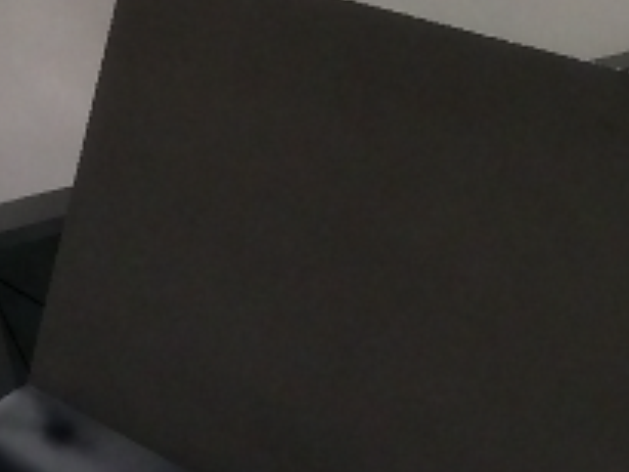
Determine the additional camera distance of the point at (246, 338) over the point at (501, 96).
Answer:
2.4 inches
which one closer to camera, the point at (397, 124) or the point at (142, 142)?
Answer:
The point at (397, 124)
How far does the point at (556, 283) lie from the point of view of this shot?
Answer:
7.4 inches
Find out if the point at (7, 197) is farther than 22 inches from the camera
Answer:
Nope
